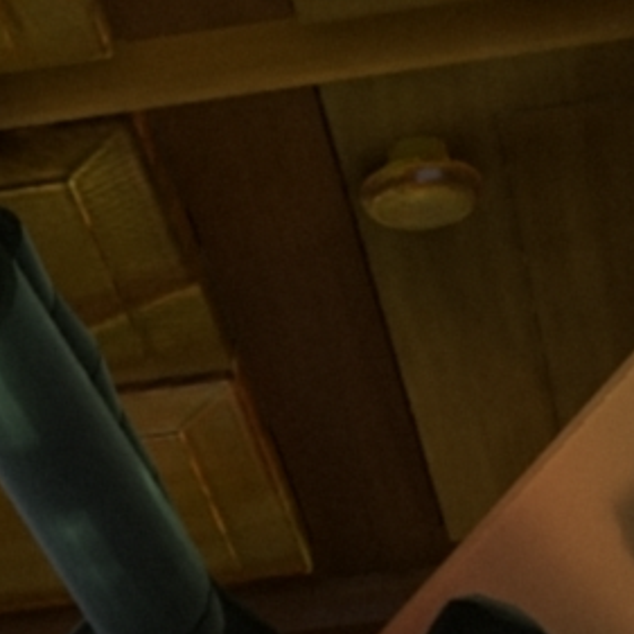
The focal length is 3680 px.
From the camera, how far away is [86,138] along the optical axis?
1.222 m

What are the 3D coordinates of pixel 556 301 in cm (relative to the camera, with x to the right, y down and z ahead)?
(9.0, -0.6, 138.9)

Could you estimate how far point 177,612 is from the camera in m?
0.842

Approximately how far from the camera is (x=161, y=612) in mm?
837

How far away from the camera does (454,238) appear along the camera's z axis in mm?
1330

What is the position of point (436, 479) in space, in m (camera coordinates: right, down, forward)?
(0.049, 0.067, 1.521)

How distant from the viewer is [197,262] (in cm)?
133.4

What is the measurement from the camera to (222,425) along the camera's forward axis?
56.82 inches

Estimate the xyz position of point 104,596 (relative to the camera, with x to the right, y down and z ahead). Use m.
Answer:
(-0.047, 0.062, 0.820)

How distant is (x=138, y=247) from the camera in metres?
1.295

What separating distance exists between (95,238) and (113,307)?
0.055 meters

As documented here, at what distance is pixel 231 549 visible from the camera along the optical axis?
1550 mm

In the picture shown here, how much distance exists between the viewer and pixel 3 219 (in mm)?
718
